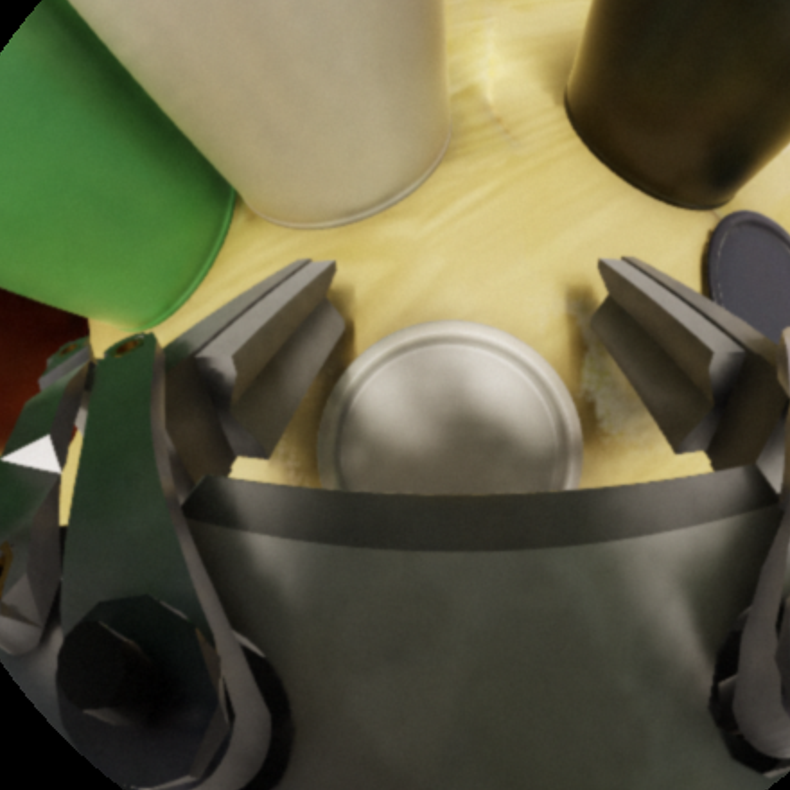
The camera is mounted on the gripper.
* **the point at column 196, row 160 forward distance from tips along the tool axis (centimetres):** 2
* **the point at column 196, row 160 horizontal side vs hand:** left
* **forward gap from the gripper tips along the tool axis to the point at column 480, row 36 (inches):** 4
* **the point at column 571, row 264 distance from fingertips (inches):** 2
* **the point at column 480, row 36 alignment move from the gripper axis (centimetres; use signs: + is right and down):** (1, -11)
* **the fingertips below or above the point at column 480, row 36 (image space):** below
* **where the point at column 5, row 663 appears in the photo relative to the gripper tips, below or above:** below
